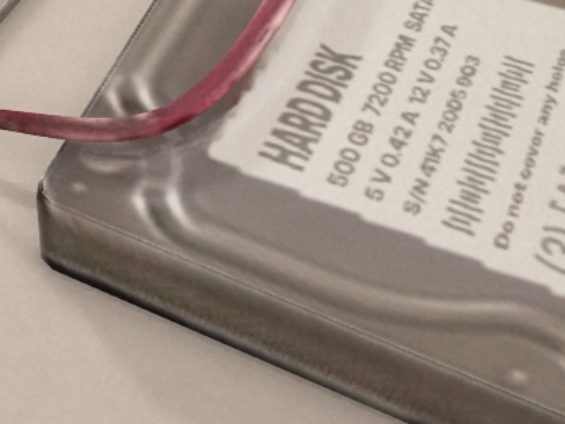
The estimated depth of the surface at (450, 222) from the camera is 6.9 in.
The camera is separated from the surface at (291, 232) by 6.7 in.
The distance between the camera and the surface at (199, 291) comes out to 6.6 in.
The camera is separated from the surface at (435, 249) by 6.8 in.
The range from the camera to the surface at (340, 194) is 6.9 in.
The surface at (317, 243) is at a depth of 6.7 in.
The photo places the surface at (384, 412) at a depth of 6.9 in.
